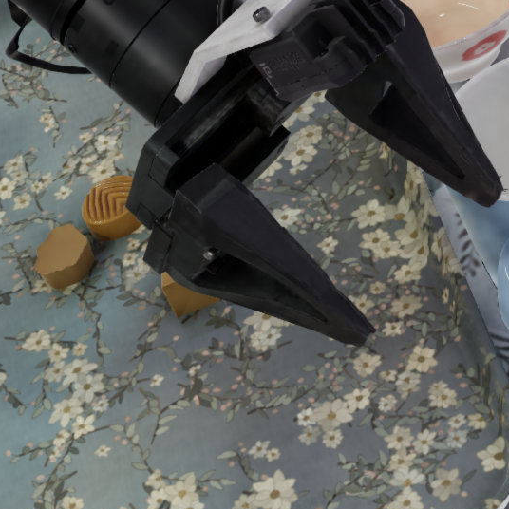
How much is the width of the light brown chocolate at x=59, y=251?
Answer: About 2.7 centimeters
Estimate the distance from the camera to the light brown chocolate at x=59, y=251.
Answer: About 101.9 centimeters
